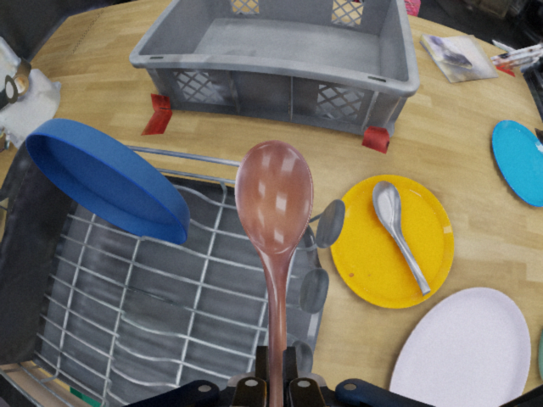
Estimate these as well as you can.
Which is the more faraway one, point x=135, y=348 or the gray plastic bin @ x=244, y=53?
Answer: The gray plastic bin @ x=244, y=53
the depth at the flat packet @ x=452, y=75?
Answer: Around 436 mm
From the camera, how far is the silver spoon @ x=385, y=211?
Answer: Around 343 mm
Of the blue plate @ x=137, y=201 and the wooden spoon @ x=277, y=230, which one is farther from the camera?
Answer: The blue plate
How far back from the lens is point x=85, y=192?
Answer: Around 287 mm
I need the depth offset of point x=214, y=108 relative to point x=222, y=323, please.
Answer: Around 119 mm
